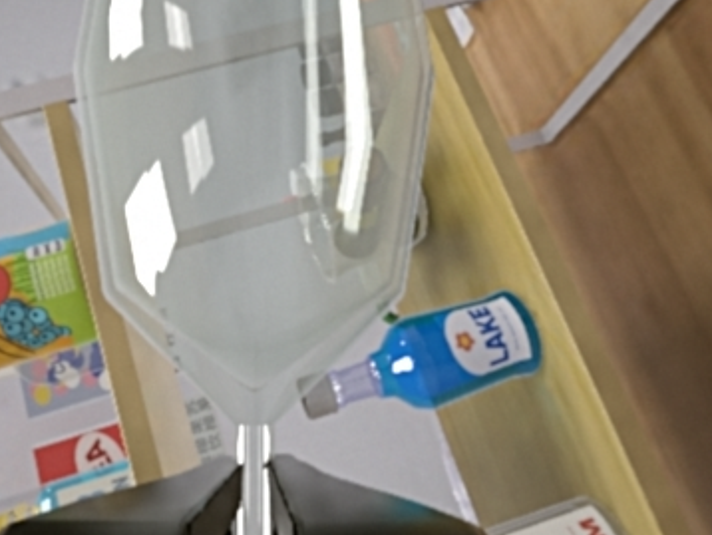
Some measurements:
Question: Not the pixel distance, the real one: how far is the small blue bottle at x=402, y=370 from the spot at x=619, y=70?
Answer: approx. 288 millimetres

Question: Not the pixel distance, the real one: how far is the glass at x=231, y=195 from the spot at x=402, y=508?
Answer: approx. 54 millimetres

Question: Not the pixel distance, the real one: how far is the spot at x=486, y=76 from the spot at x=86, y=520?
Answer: approx. 596 millimetres

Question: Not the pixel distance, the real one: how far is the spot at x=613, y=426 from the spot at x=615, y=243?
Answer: approx. 277 millimetres

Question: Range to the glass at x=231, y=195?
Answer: approx. 101 millimetres

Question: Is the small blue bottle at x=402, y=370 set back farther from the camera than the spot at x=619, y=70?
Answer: no

